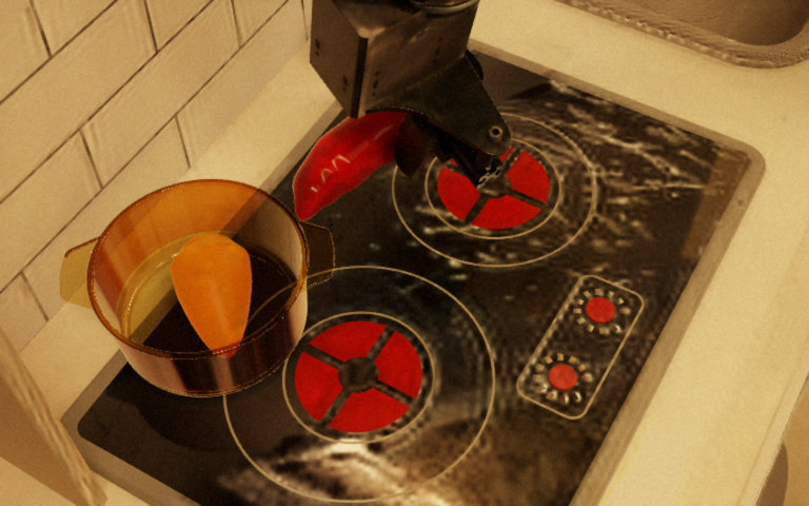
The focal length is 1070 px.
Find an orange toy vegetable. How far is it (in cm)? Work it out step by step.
Pixel: (221, 271)
Opposite edges: (180, 301), (251, 277)
Size in pixels = sqrt((251 - 180)^2 + (301 - 277)^2) = 75 px
True size ≈ 3.0 cm
Distance from the camera = focal length * true size / size in pixels = 1070 * 3.0 / 75 = 42.8 cm
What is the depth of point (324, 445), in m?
0.409
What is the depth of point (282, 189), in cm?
48.5
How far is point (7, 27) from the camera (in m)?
0.360
